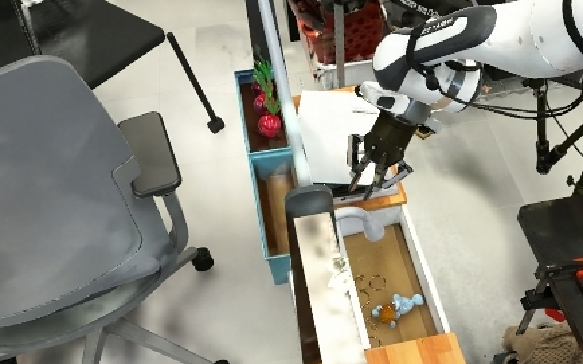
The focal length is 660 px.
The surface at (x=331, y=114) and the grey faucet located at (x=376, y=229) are 0.44 metres apart.
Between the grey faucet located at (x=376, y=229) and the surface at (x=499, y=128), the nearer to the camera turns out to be the grey faucet located at (x=376, y=229).
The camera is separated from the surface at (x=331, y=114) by 1.58 metres.
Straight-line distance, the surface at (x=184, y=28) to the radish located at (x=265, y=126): 1.62 metres.
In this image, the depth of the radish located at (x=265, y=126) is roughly 1.40 metres.
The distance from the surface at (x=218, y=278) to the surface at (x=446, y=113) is 1.04 metres.
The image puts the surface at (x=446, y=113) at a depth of 2.41 metres.
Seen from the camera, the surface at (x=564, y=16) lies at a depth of 0.77 metres.
